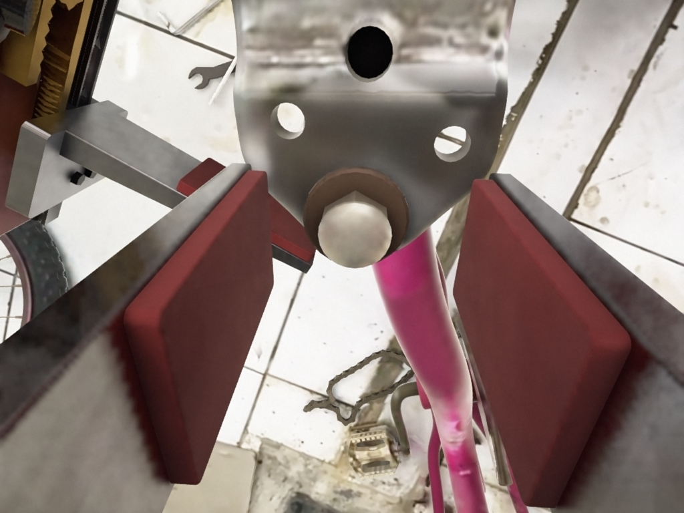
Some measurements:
Prompt: to get to point (43, 5), which way does the gripper go and how far on each axis
a) 6.8 cm to the right, 3.8 cm down and 2.8 cm forward
b) 6.8 cm to the left, 3.8 cm up and 2.8 cm forward
c) 6.8 cm to the left, 3.8 cm down and 2.8 cm forward
d) 6.8 cm to the right, 3.8 cm up and 2.8 cm forward
Response: b

Prompt: Lateral offset direction of point (292, 241) relative to the TCP: left or right?
a) left
b) right
Response: a

Prompt: Which way should you move, and how far in each direction, so you point directly at point (499, 52)?
a) 2.3 cm to the right and 3.0 cm up
b) 2.3 cm to the right and 3.0 cm down
c) 2.3 cm to the left and 3.0 cm down
d) 2.3 cm to the left and 3.0 cm up
Response: a

Prompt: What is the remaining forward travel for the fingers to reach point (292, 241)?
a) 6.7 cm
b) 13.0 cm
c) 3.4 cm
Response: c

